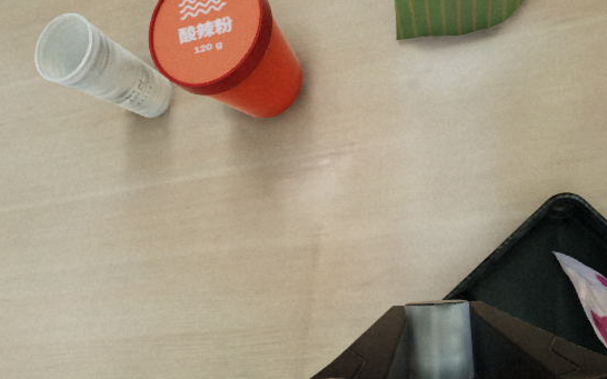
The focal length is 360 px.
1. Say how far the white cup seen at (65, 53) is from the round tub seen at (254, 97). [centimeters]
Close to 22.1 cm.
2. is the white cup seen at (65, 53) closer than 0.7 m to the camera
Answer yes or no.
yes
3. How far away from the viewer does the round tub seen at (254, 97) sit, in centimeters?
40.2 cm, roughly.
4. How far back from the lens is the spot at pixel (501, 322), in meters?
Looks like 0.072 m.
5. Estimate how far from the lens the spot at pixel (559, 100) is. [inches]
12.0 in, roughly.
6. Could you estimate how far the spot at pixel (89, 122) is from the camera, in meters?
Roughly 0.586 m from the viewpoint.
